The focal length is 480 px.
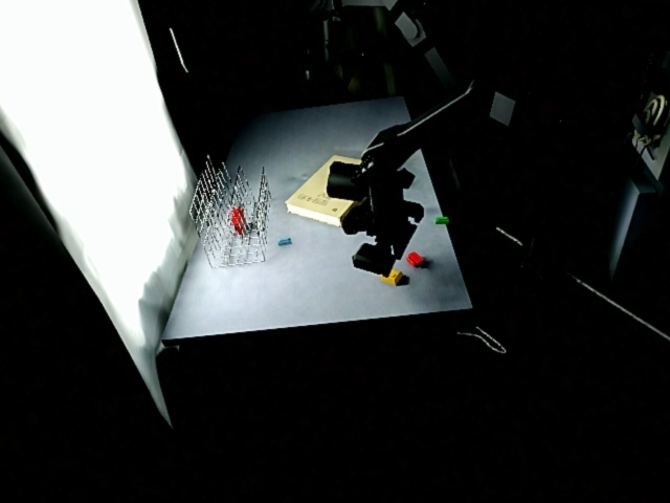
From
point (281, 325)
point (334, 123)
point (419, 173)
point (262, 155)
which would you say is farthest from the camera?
point (334, 123)

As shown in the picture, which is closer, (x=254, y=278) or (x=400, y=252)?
(x=400, y=252)

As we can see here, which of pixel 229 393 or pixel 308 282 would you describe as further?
pixel 229 393

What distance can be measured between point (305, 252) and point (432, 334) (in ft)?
1.078

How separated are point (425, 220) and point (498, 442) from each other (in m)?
0.506

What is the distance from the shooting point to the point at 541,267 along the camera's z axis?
0.749 m

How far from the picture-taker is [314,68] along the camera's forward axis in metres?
1.248

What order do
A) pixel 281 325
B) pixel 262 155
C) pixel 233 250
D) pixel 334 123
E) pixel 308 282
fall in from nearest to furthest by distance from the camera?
pixel 281 325, pixel 308 282, pixel 233 250, pixel 262 155, pixel 334 123

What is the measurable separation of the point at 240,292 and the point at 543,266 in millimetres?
578

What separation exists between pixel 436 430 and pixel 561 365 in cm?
53.6

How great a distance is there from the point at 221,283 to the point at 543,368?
0.647m

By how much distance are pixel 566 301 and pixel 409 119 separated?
870 mm

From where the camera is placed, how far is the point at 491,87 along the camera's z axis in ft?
2.057

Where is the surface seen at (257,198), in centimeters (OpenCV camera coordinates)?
(-20.5, -13.9, 125.6)

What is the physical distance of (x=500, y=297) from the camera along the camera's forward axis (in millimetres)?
894

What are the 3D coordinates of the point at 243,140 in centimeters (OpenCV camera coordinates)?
(-29.2, -35.2, 152.2)

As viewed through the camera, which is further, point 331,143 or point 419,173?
point 331,143

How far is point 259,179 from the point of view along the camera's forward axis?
1.327 metres

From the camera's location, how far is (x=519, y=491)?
3.817ft

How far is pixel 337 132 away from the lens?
147.8cm

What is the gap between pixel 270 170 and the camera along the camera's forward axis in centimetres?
135.8

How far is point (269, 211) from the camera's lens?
1.204 metres

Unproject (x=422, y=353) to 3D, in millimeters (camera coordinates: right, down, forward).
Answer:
(193, 226, 1065)
